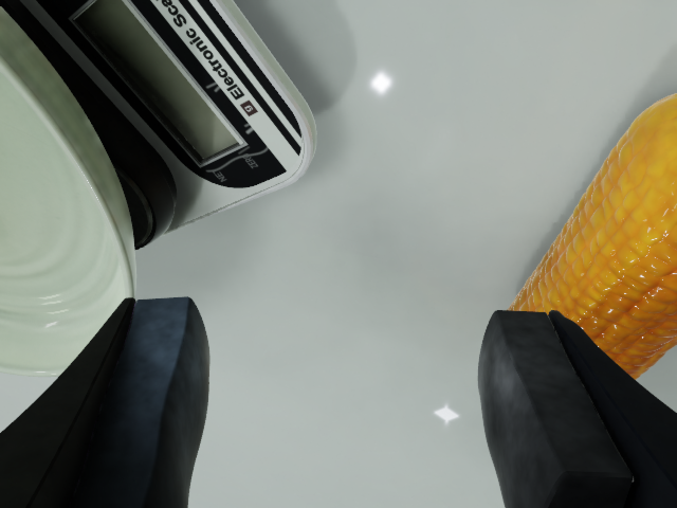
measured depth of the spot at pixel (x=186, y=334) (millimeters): 105
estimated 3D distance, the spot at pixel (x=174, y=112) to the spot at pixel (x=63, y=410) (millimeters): 118
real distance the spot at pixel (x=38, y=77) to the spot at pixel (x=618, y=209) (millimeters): 139
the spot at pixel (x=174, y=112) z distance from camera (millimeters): 184
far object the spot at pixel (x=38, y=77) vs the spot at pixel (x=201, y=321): spot at pixel (x=38, y=77)
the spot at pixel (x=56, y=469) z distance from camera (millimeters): 77
